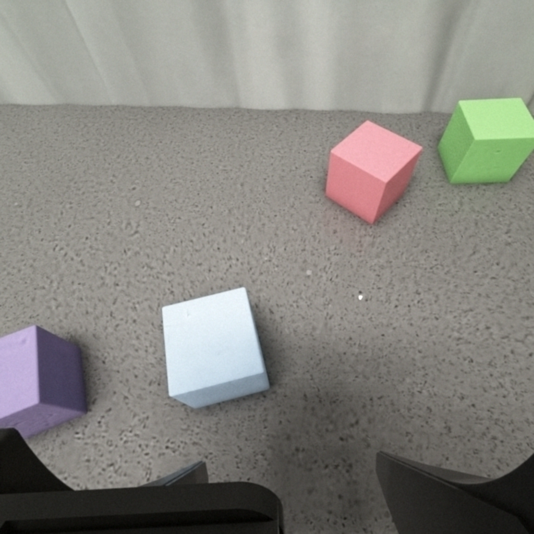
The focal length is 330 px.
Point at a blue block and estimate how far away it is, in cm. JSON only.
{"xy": [214, 347], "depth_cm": 19.6}
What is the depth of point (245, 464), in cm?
21.3
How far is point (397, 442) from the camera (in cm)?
21.3
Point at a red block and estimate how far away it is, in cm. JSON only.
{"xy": [376, 182], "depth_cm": 26.1}
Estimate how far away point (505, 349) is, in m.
0.24
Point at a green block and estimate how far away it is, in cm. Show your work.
Location: (504, 136)
Edges: (484, 99), (487, 182)
Size in pixels = sqrt((487 - 484)^2 + (182 - 99)^2) = 83 px
Actual size ≈ 7.4 cm
Depth = focal length * actual size / size in pixels = 330 * 7.4 / 83 = 29.4 cm
